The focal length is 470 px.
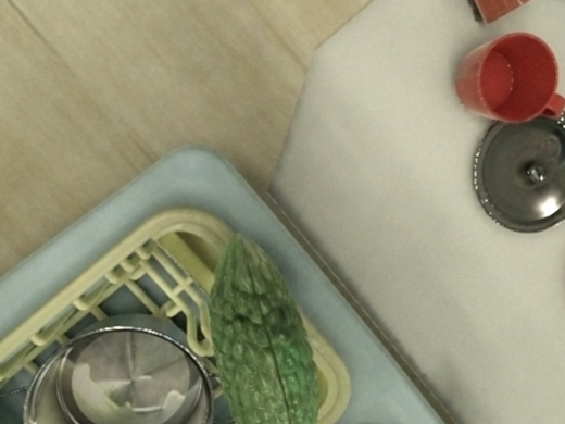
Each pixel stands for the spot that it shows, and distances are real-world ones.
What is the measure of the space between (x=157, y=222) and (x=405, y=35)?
0.713ft

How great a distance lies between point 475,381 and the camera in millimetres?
383

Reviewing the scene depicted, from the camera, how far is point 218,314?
20.0 cm

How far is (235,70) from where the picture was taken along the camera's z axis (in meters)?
0.29

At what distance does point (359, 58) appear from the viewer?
1.029ft

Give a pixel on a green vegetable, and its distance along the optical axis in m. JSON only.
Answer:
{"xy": [281, 389], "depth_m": 0.197}

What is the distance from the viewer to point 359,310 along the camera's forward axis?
13.53 inches

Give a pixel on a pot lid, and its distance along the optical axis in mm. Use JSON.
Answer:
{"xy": [516, 173], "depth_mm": 345}

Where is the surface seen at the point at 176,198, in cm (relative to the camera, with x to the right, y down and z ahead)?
(-5.0, -0.8, 22.2)

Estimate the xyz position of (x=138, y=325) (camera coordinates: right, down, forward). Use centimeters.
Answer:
(-8.0, 6.1, 26.9)

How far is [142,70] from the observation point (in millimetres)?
287

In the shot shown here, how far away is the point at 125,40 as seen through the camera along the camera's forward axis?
0.28 meters

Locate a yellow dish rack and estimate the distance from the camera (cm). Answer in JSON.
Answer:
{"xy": [184, 236], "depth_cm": 26.5}

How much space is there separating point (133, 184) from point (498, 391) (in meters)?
0.34

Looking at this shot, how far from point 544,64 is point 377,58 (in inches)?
4.33

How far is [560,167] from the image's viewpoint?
0.35 metres

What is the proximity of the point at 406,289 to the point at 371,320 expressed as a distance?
0.04 m
